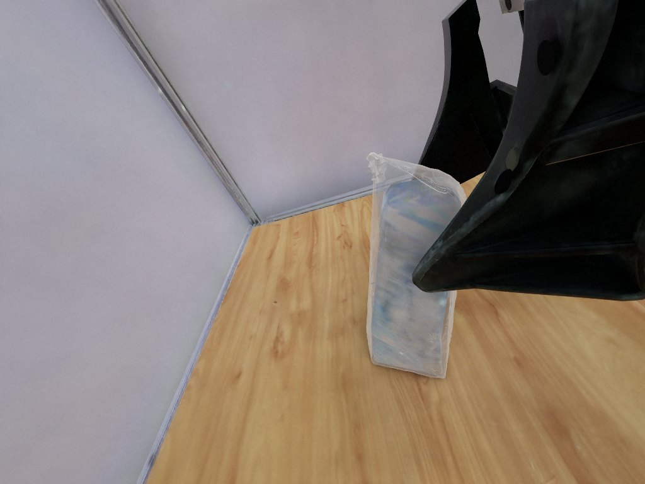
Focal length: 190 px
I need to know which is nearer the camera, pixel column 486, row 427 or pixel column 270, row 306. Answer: pixel column 486, row 427
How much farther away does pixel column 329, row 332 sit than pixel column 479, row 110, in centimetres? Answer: 16.5 cm
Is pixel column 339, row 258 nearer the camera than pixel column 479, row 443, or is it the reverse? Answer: pixel column 479, row 443
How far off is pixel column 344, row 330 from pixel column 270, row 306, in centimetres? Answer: 15.0 cm
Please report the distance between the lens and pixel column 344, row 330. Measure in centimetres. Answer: 29.2 cm
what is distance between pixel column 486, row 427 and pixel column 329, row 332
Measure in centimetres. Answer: 18.8 cm
